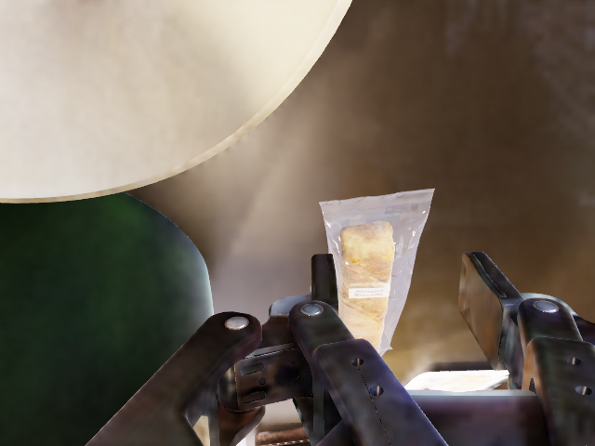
Operator: Tell me the distance from the viewpoint to point 560,291. Give it in centimeters.
Robot: Point 560,291 is at a depth of 30.5 cm.
Operator: the depth at point 11,375? Give it in centimeters.
Robot: From the viewpoint of this photo, point 11,375 is 14.3 cm away.
Operator: Could you estimate how far point 297,433 is from the camera? Give it in centimeters.
Robot: The distance from the camera to point 297,433 comes out to 52.5 cm.
Operator: How far apart are point 297,32 and point 11,375 in real space, point to point? Give it in centimeters.
Robot: Between point 297,32 and point 11,375, the distance is 12.2 cm.
Operator: Verify: point 471,103 has smaller depth from the camera than point 515,347. Yes or no?
Robot: no
Operator: Distance, point 560,291 to point 297,433? Give it in centimeters.
Robot: Measured in 3D, the distance from point 560,291 to point 297,433 is 32.3 cm.
